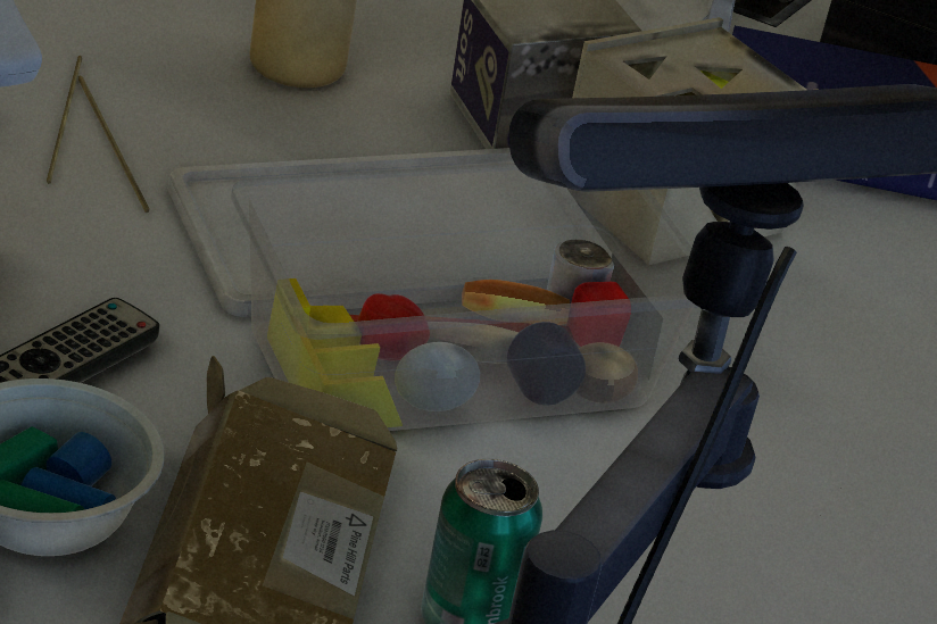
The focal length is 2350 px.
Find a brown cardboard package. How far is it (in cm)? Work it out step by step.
Position in the image: (292, 497)
Edge pixels: (164, 507), (364, 574)
Size in pixels = √((364 − 164)² + (574 − 507)²) = 211 px
Physical size ≈ 14.5 cm
Distance = focal length × physical size / size in pixels = 2350 × 14.5 / 211 = 161.5 cm
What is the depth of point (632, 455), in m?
0.831
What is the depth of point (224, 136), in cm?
205.5
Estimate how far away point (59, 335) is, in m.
1.748
